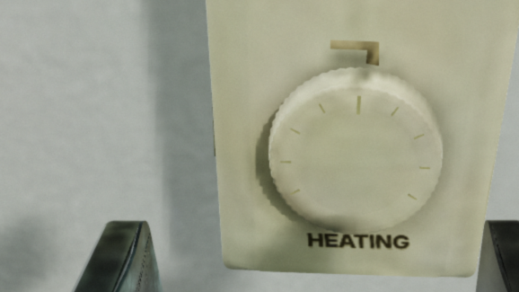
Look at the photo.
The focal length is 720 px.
the thermostat knob lateral displacement from the fingertips (mm; use signs: + is right) = 5
sideways move to the spot at [67, 228] (mm; use signs: + is right) = -87
fingertip advance needed to reach the thermostat knob (mm) = 39
